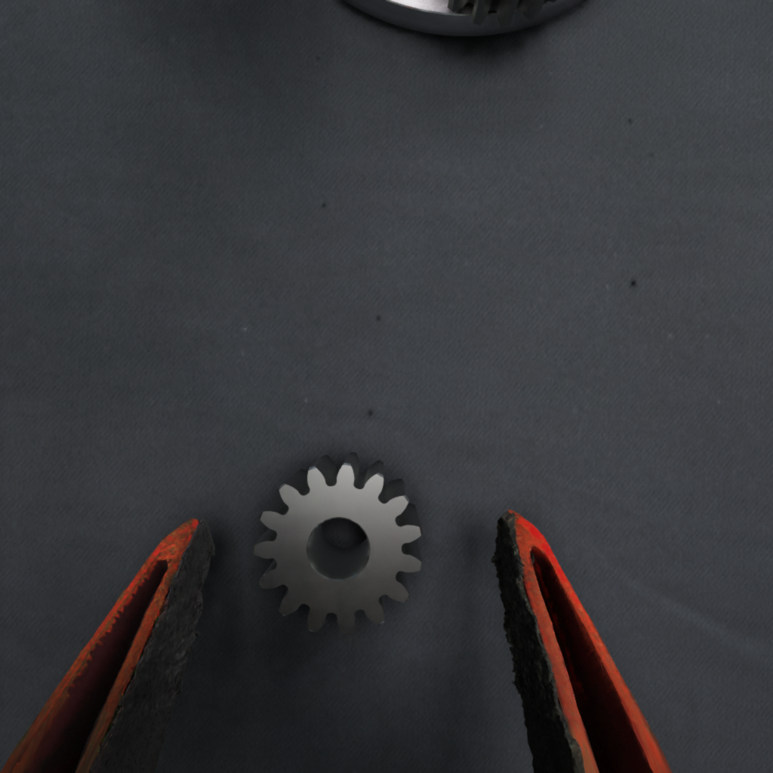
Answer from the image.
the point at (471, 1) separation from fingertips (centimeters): 14.8
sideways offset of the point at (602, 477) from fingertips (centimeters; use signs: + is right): 7.4
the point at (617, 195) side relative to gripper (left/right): right
